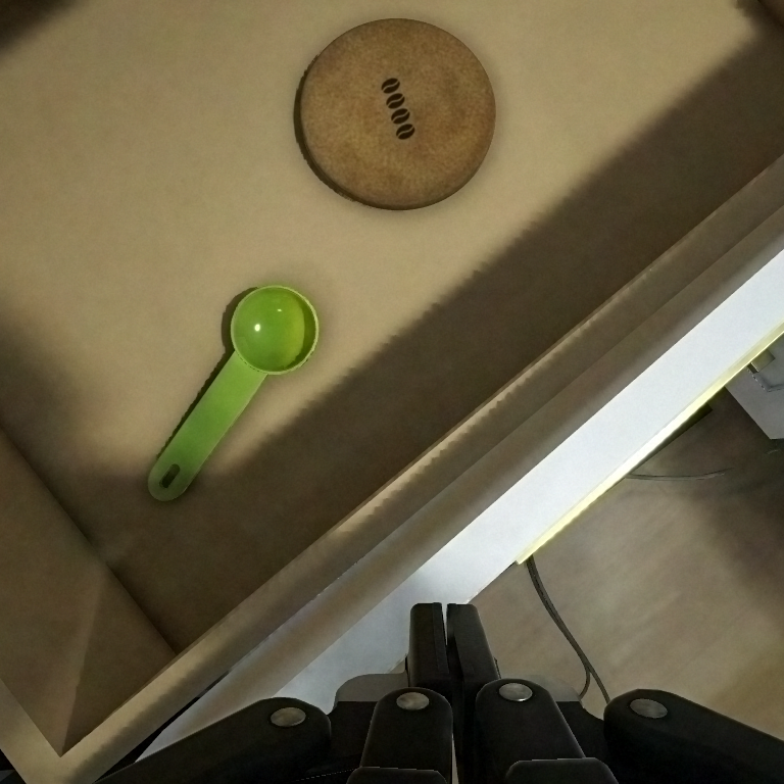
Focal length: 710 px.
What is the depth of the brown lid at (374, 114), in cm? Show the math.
Real size: about 9.7 cm
Edge pixels: (299, 114), (495, 114)
Size in pixels = 495 - 299 = 196 px
Distance from the camera = focal length * real size / size in pixels = 710 * 9.7 / 196 = 35.1 cm
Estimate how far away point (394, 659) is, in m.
0.18
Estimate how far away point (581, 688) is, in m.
1.04
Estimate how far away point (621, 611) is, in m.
1.05
